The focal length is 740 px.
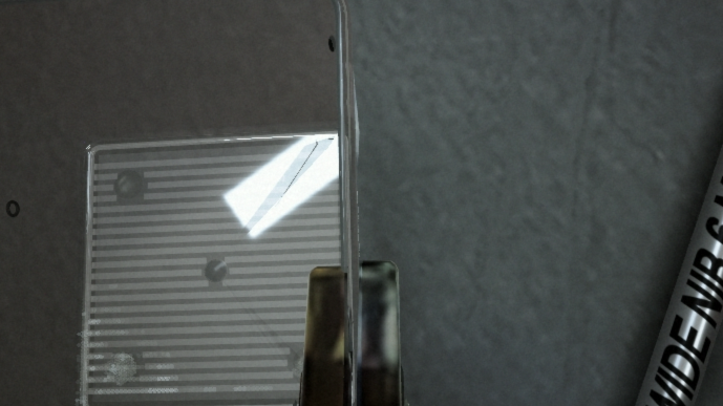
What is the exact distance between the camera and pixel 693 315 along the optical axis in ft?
0.590

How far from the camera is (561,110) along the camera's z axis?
20.6 centimetres

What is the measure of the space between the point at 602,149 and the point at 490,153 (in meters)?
0.030

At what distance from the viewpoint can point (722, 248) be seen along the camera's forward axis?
18.1 cm

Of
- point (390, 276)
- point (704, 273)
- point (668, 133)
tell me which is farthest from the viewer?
point (668, 133)

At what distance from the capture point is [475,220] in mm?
205

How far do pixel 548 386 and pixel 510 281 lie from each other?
29 millimetres

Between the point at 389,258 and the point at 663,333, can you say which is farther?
the point at 389,258

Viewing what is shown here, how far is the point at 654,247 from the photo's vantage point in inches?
7.78

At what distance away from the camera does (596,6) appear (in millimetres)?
210

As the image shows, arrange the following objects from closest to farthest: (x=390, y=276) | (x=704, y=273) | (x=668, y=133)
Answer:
1. (x=390, y=276)
2. (x=704, y=273)
3. (x=668, y=133)

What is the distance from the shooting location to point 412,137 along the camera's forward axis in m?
0.211

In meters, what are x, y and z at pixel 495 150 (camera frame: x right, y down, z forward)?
(0.038, -0.015, 0.208)

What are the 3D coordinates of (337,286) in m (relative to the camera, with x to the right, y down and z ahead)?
(-0.004, 0.014, 0.126)

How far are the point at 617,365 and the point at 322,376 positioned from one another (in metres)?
0.110

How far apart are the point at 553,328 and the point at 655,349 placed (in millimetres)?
26

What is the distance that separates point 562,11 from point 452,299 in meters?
0.088

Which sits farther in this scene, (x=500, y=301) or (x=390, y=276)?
(x=500, y=301)

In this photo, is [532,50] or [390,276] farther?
[532,50]

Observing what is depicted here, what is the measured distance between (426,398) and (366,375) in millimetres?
91

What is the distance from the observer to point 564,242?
20.1 cm

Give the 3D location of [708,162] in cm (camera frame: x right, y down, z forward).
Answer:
(9.3, -1.1, 19.9)

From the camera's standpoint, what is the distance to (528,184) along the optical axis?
0.205 m
